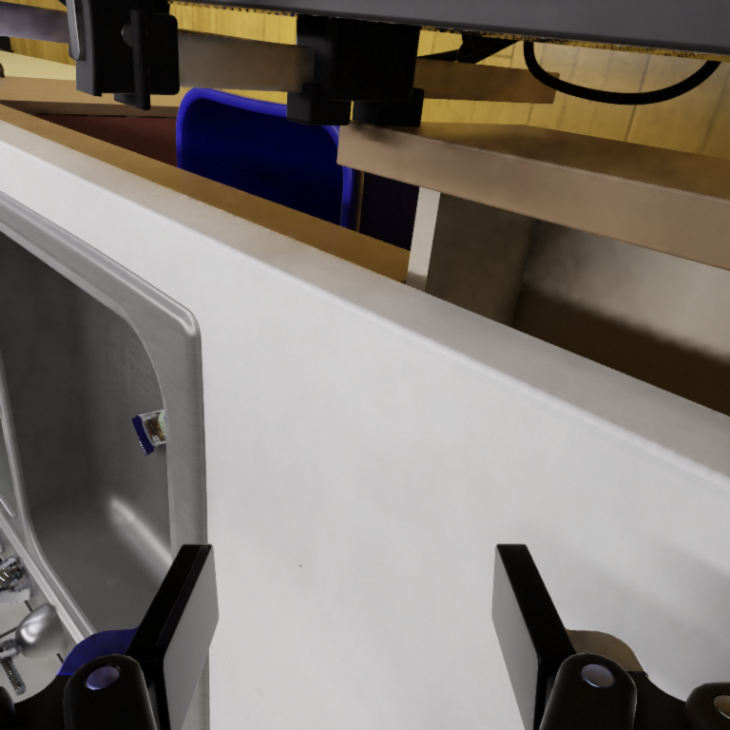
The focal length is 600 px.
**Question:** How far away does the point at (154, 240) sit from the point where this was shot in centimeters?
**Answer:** Roughly 31.6 cm.

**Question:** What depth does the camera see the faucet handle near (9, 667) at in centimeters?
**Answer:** Roughly 65.2 cm.

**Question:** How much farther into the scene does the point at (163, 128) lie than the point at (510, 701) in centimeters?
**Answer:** Roughly 92.6 cm.

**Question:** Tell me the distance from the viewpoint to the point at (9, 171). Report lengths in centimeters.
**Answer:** Roughly 44.2 cm.

